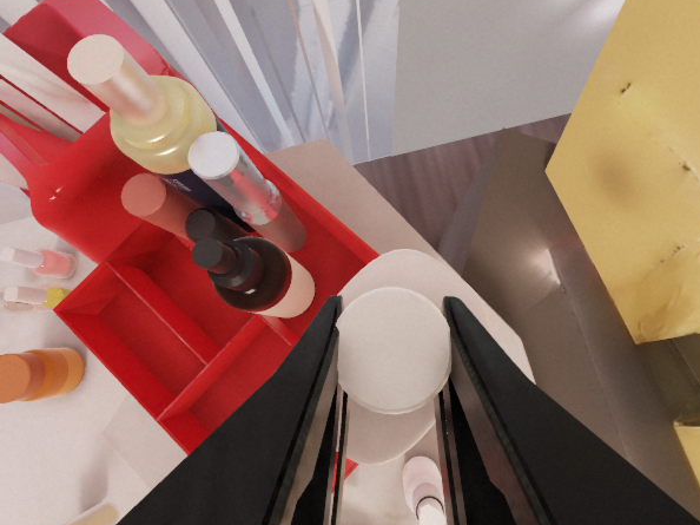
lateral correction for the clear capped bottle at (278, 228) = left
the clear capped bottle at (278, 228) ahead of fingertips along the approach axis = 15 cm
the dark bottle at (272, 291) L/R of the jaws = left
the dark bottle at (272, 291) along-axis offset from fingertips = 9 cm
